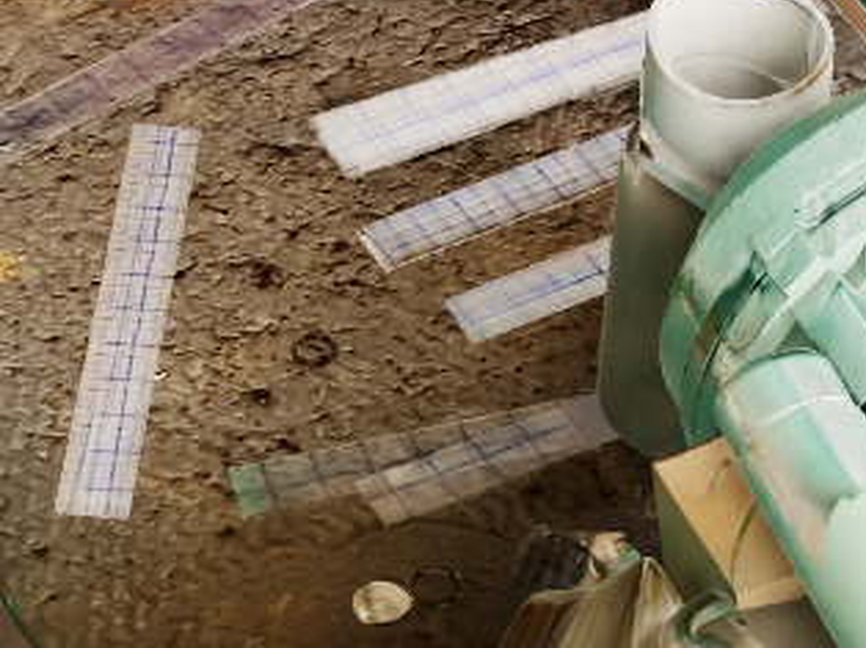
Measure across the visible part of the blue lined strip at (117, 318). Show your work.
True size ≈ 2.9 cm
Opposite edges: (93, 314), (164, 328)
Apparent size = sqrt((164 - 93)^2 + (328 - 314)^2) = 72 px
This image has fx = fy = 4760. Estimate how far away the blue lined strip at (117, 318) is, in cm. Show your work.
Distance from the camera = focal length * true size / apparent size = 4760 * 2.9 / 72 = 191.7 cm
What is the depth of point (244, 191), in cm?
194.7
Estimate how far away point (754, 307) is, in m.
1.67
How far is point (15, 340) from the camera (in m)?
1.87
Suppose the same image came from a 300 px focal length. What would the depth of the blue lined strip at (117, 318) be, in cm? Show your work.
Distance from the camera = focal length * true size / apparent size = 300 * 2.9 / 72 = 12.1 cm
